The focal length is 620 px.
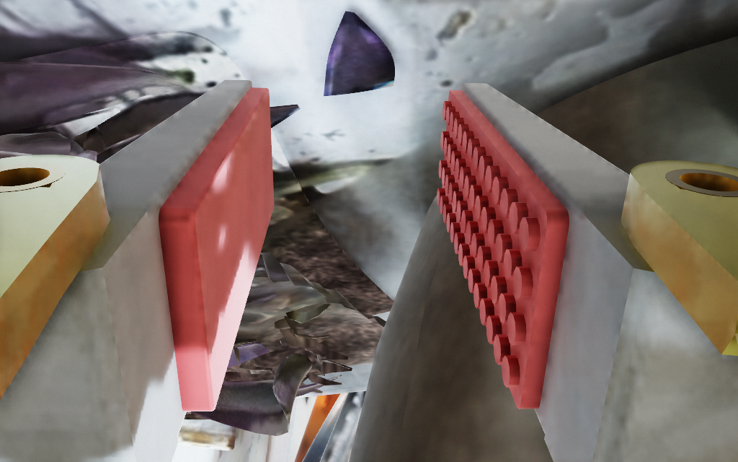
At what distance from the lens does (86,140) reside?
0.150 m

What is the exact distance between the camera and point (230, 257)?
0.227 feet

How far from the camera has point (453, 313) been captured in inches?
5.17

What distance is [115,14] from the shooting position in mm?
125

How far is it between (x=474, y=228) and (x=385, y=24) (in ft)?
0.215

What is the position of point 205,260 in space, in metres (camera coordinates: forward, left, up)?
(0.057, 0.015, -0.003)

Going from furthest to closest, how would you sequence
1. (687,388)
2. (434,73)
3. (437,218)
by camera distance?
(437,218)
(434,73)
(687,388)

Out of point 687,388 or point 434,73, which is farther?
point 434,73

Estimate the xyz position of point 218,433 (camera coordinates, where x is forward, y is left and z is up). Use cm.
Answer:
(43.6, 10.6, -14.3)

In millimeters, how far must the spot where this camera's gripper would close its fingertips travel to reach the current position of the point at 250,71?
50

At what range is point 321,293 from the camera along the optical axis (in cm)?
20.4

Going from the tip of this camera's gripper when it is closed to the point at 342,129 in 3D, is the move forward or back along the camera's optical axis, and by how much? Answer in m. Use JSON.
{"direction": "forward", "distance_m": 0.058}

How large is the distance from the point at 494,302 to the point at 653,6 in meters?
0.091

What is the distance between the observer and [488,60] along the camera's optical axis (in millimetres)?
140

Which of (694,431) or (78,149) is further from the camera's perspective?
(78,149)

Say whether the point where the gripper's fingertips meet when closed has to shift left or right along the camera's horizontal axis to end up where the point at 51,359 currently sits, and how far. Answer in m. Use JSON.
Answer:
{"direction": "left", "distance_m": 0.019}

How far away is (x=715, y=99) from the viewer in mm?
118

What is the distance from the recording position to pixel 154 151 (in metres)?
0.064

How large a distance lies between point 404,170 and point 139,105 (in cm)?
7.6

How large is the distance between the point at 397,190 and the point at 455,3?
0.079m

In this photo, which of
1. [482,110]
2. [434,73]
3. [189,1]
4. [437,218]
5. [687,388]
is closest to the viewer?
[687,388]

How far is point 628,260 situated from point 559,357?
1.6 centimetres

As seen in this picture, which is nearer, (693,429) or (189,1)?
(693,429)

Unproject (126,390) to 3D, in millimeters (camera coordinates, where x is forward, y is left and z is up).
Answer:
(45, 18, -11)

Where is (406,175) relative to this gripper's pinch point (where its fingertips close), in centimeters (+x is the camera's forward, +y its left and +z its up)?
(8.1, -1.4, 0.4)

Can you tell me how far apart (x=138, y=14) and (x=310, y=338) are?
129 millimetres

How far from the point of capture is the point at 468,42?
0.442ft
